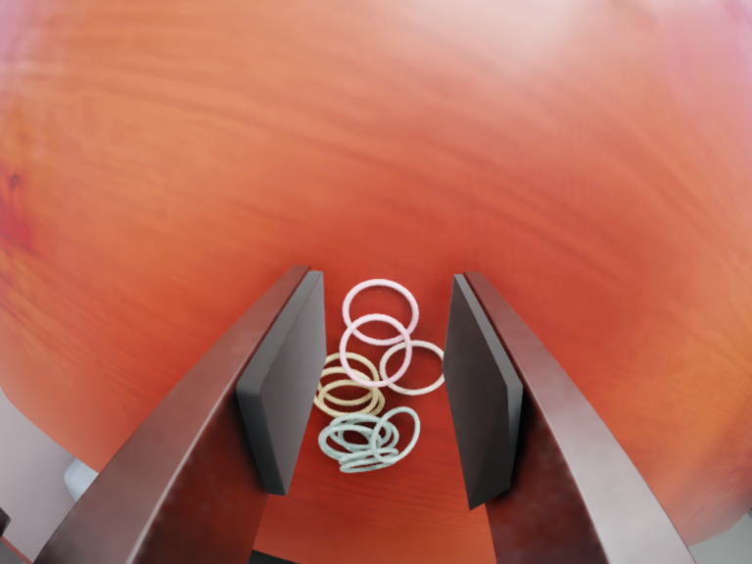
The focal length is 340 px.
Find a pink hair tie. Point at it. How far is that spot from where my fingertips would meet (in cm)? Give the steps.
Where the fingertips would meet: pixel (384, 319), depth ~ 7.7 cm
Pink hair tie: pixel (367, 317), depth ~ 8.9 cm
Ahead = object depth - fingertip depth = 8.9 - 7.7 = 1.2 cm
Right of the fingertips ~ -0.4 cm
Down from the fingertips ~ 0.1 cm
Straight-line distance = sqrt(ahead**2 + right**2 + down**2) = sqrt(1.2**2 + (-0.4)**2 + 0.1**2) = 1.3 cm
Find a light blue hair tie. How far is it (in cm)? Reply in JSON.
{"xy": [377, 457], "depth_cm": 9.6}
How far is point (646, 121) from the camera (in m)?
0.068
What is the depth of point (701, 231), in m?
0.078
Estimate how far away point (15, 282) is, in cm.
9.7
